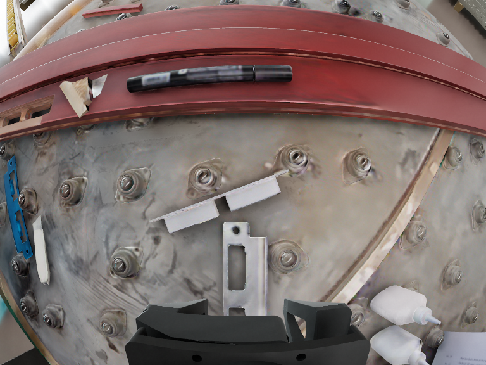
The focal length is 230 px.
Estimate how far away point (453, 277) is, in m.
0.186
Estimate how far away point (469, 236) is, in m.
0.207
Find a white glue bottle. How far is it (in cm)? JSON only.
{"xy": [412, 310], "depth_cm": 14.0}
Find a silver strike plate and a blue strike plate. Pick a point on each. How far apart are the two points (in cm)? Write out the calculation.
Silver strike plate: at (255, 275), depth ≈ 19.7 cm
Blue strike plate: at (24, 246), depth ≈ 19.6 cm
Offset across the image ≈ 28.7 cm
Depth offset = 19.7 - 19.6 = 0.1 cm
Total distance = √(offset across the image² + depth offset²) = √(28.7² + 0.1²) = 28.7 cm
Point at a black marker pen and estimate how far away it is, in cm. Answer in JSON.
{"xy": [192, 74], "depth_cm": 17.4}
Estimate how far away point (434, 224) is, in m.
0.211
